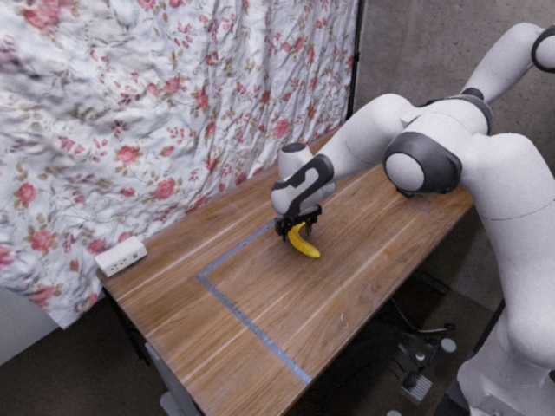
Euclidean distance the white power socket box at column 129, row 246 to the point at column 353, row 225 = 29.5 in
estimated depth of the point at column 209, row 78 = 44.4 in
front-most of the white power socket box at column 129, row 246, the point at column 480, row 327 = the white power socket box at column 129, row 246
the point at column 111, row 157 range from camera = 39.0 in
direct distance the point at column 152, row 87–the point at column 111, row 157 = 8.8 in
